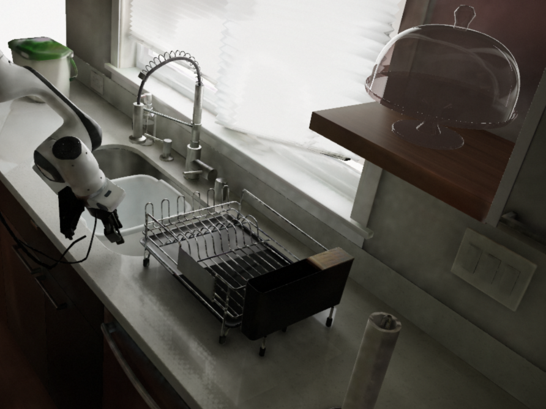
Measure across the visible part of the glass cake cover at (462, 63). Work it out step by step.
Real size ≈ 23.9 cm
Opposite edges: (386, 44), (519, 78)
Apparent size = sqrt((519 - 386)^2 + (78 - 44)^2) = 137 px
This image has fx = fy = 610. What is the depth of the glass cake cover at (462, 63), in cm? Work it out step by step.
Distance = focal length * real size / apparent size = 610 * 23.9 / 137 = 106.4 cm
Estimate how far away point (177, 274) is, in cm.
153.0
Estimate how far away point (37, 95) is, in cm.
145.1
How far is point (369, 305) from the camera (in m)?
1.599
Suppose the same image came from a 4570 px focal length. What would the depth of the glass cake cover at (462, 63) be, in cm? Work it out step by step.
Distance = focal length * real size / apparent size = 4570 * 23.9 / 137 = 797.2 cm
